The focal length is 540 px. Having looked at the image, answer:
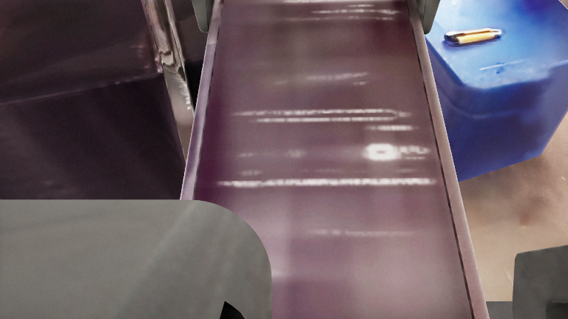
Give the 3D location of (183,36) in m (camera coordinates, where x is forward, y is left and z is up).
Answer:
(0.287, 0.054, 0.066)

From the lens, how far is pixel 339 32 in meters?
0.201

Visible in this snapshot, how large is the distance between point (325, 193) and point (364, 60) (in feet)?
0.195

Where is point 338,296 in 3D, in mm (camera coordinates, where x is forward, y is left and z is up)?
(136, -14, -35)

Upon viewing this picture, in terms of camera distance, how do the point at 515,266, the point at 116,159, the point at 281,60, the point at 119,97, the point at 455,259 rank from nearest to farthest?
the point at 515,266 → the point at 455,259 → the point at 281,60 → the point at 119,97 → the point at 116,159

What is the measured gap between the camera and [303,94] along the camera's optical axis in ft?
0.596

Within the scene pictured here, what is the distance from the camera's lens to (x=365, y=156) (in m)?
0.164

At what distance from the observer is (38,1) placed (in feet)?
1.017

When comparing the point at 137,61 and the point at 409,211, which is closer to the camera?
the point at 409,211

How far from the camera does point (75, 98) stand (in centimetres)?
26.2

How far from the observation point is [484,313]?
0.131 metres

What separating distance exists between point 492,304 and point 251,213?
1157 mm

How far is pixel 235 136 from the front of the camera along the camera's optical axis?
17.1 cm

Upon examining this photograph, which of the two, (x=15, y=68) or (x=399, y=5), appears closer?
(x=399, y=5)

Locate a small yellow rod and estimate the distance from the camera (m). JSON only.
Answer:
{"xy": [473, 36], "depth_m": 1.414}

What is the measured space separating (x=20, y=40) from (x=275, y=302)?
0.227 meters

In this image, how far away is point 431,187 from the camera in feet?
0.510

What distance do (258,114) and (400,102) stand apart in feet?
0.154
